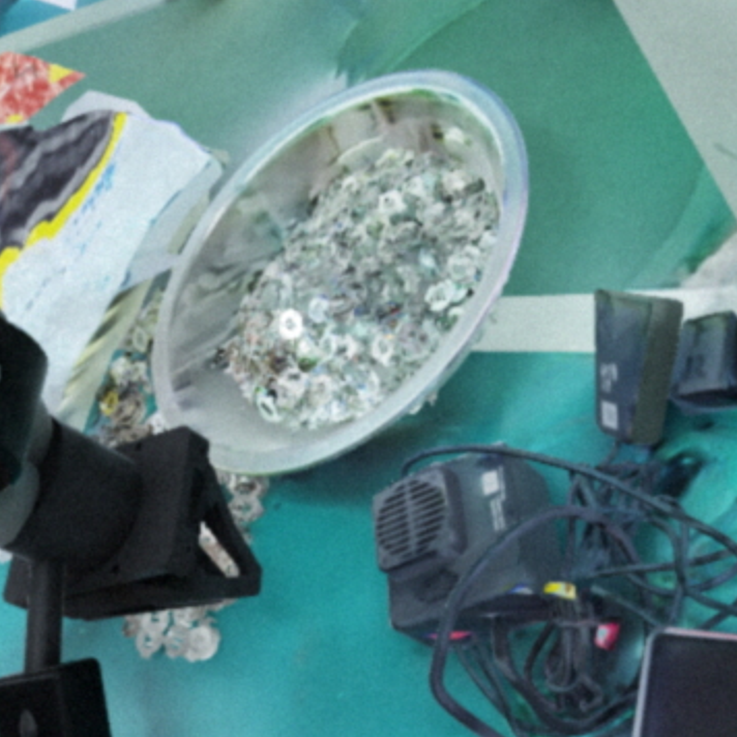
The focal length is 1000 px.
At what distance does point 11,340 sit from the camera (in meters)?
0.356

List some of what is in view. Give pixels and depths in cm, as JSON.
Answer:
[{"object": "metal bowl", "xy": [495, 137], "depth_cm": 54.7}]

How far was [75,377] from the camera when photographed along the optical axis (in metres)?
0.685

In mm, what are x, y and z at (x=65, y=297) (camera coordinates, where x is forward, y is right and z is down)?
(662, -201, -47)

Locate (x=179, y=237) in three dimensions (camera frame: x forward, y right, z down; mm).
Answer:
(691, -131, -91)

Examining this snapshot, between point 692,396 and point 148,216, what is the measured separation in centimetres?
36.7

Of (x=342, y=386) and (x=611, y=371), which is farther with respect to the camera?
(x=342, y=386)

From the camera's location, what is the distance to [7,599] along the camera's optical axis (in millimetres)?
452

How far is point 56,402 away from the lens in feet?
2.258

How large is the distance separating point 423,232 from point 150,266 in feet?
0.629

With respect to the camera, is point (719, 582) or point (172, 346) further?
point (172, 346)

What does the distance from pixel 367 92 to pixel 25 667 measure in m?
0.406

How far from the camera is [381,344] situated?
587 millimetres

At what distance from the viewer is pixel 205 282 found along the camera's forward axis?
67.2cm

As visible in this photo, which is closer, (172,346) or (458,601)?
(458,601)

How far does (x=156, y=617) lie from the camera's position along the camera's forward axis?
0.626 metres

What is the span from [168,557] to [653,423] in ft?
0.763

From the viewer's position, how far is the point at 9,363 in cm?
35.2
